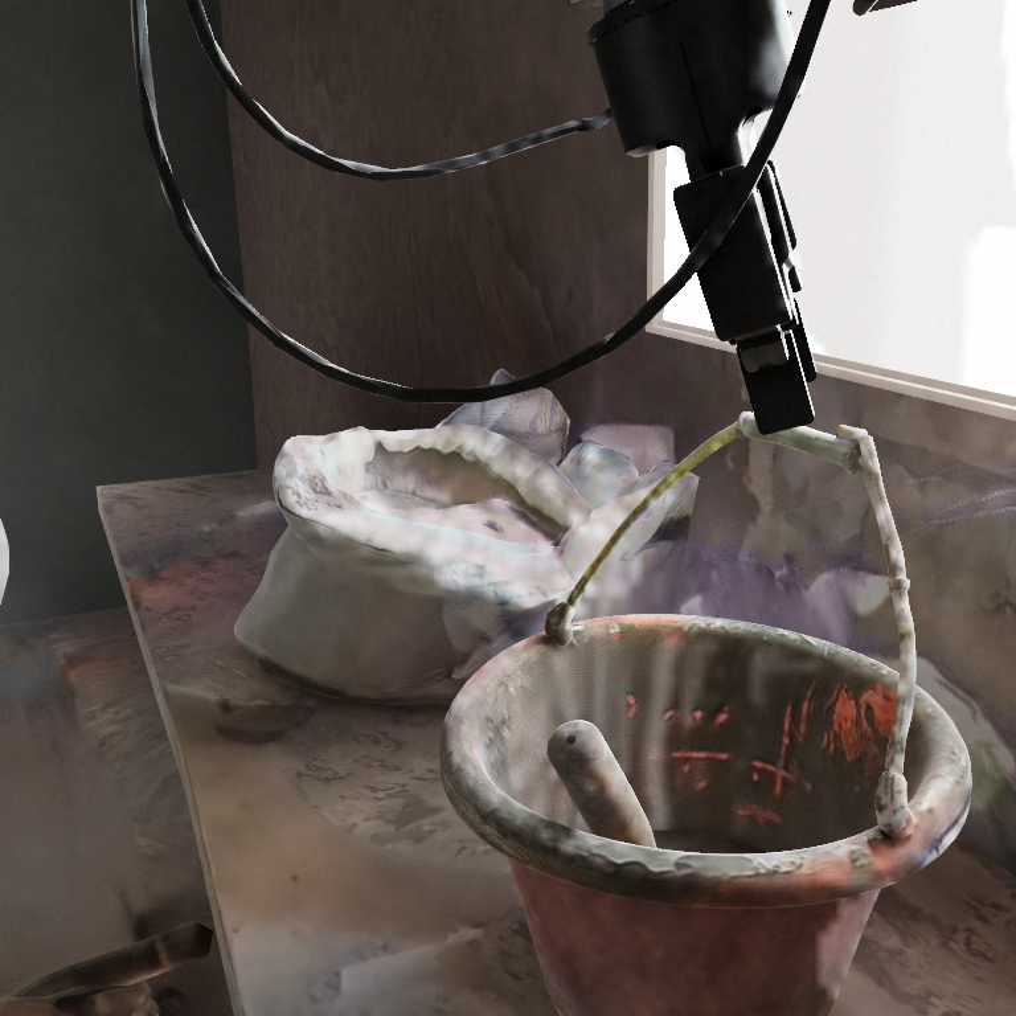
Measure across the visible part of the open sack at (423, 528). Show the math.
Physical size ≈ 29.1 cm
Edge pixels: (380, 703), (449, 424)
Size in pixels = √((449 - 380)² + (703 - 424)²) = 287 px
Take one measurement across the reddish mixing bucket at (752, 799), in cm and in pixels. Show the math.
Physical size ≈ 24.5 cm
Edge pixels: (457, 813), (915, 674)
Size in pixels = √((915 - 457)² + (813 - 674)²) = 479 px
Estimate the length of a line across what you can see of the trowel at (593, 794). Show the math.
Physical size ≈ 2.9 cm
Edge pixels: (575, 805), (625, 776)
Size in pixels = √((625 - 575)² + (805 - 776)²) = 58 px
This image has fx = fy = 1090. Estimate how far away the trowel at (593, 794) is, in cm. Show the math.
Depth = focal length × physical size / size in pixels = 1090 × 2.9 / 58 = 54.5 cm
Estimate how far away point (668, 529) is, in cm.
103.9
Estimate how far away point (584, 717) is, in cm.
75.3
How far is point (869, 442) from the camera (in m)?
0.574
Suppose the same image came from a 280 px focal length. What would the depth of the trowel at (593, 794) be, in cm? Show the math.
Depth = focal length × physical size / size in pixels = 280 × 2.9 / 58 = 14.0 cm
